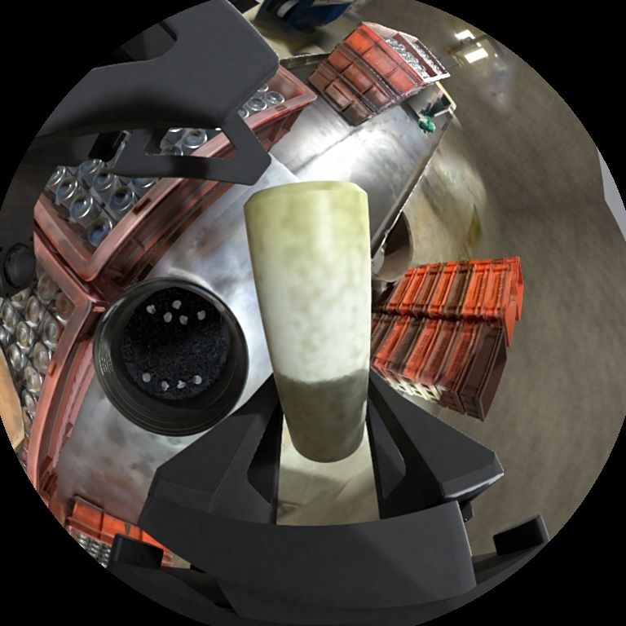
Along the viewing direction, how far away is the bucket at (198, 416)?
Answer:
0.296 m
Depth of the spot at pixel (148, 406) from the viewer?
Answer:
0.276 m
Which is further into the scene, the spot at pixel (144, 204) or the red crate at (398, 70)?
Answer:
The red crate at (398, 70)
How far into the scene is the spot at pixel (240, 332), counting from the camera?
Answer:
0.290 m
